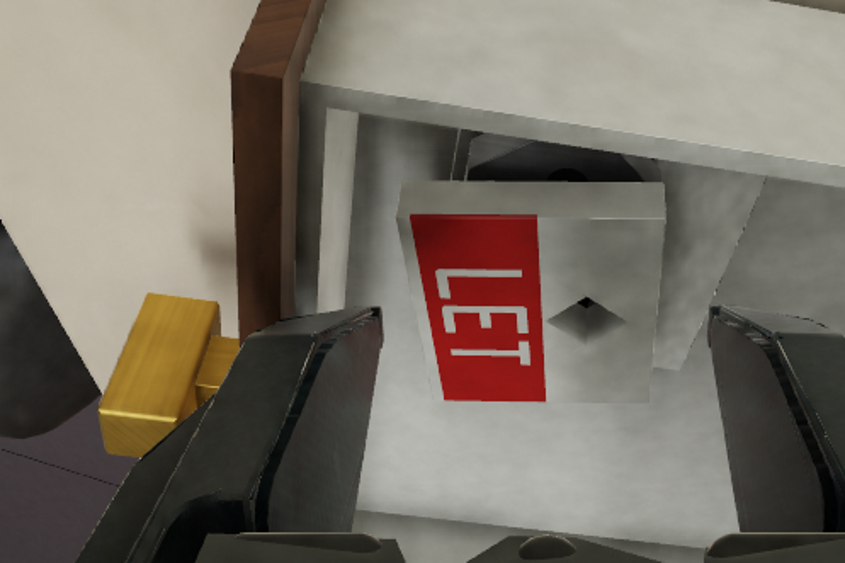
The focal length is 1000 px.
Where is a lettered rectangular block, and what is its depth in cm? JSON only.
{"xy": [476, 344], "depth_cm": 15.4}
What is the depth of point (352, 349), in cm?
11.3
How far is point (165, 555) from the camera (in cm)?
7.5
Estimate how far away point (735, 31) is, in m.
0.128
